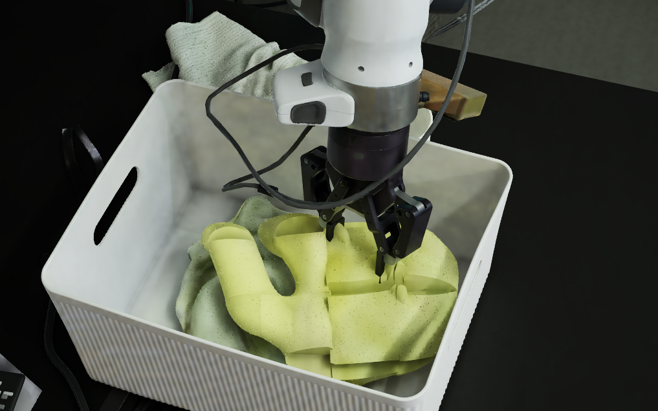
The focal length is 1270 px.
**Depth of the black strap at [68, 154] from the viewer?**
around 150 centimeters

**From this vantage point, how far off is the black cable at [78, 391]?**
around 129 centimeters

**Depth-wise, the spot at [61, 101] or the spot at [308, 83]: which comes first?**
the spot at [308, 83]

